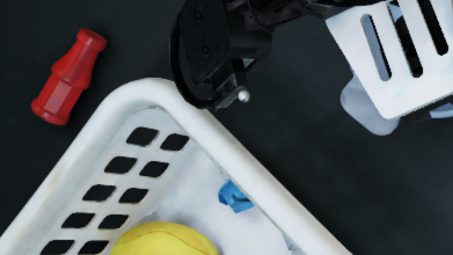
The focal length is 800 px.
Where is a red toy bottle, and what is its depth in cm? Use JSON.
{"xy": [60, 87], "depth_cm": 62.0}
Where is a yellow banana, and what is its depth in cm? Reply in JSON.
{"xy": [156, 237], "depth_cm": 56.2}
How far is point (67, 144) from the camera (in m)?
0.645
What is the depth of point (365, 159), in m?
0.547
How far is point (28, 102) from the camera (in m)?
0.666
